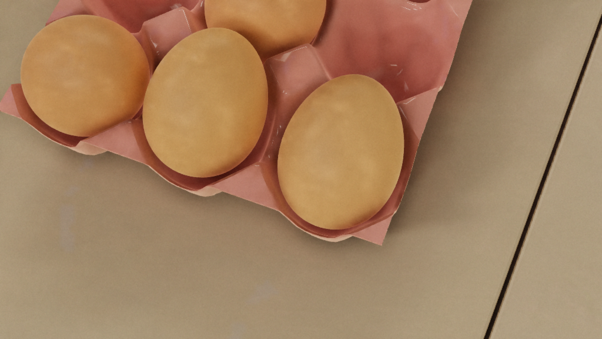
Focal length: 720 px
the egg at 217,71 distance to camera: 22 centimeters
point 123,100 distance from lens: 24 centimeters
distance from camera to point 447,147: 27 centimeters
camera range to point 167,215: 27 centimeters
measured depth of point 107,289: 25 centimeters
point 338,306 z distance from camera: 25 centimeters
